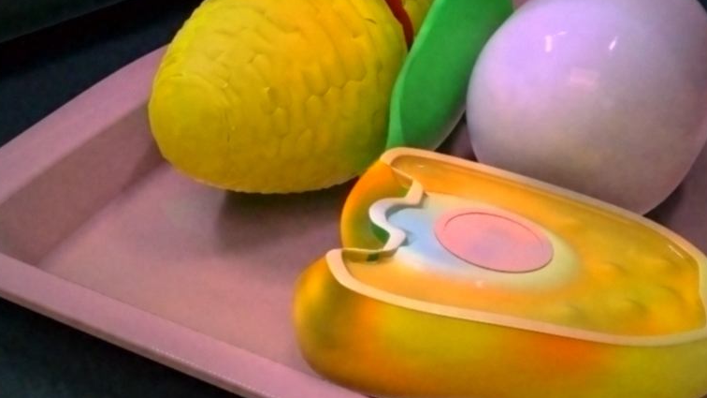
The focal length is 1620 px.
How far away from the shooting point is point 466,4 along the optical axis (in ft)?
0.905

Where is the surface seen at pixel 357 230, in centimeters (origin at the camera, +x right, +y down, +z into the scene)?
(0.1, 0.5, 23.9)

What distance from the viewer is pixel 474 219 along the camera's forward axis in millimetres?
230

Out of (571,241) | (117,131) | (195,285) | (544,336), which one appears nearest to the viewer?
(544,336)

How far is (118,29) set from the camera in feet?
1.152

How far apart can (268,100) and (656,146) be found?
0.198 feet

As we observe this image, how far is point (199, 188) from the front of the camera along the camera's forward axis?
0.282 m

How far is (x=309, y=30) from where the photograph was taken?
10.06 inches

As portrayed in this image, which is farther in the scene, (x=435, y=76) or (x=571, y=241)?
(x=435, y=76)

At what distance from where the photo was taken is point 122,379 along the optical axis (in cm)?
23.6

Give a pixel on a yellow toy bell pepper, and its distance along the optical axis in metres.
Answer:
(498, 325), 0.206 metres

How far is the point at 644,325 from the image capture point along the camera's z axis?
21.5cm

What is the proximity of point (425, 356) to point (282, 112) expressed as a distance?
0.060 metres

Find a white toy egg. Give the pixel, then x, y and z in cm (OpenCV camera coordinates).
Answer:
(613, 37), at (4.0, -2.5, 24.8)

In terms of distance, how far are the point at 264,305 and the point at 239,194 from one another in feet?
0.119

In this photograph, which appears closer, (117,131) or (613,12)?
(613,12)

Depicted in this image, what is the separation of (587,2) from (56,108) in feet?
0.376

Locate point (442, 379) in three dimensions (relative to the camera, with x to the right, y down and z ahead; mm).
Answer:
(12, 23, 209)

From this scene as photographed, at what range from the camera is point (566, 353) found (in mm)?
207
